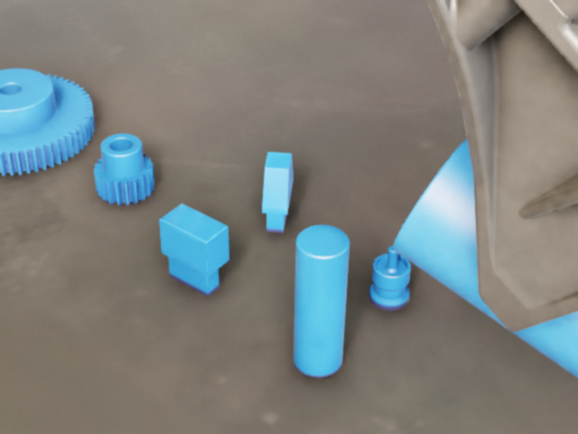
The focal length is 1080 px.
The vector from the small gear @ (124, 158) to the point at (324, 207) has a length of 0.077 m.
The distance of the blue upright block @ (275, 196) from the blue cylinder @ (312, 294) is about 0.076 m.
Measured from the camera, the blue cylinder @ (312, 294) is 0.317 m away.
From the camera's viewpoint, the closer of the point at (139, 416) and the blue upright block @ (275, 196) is the point at (139, 416).
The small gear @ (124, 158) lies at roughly 0.398 m from the camera.
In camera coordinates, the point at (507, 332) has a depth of 0.356 m.
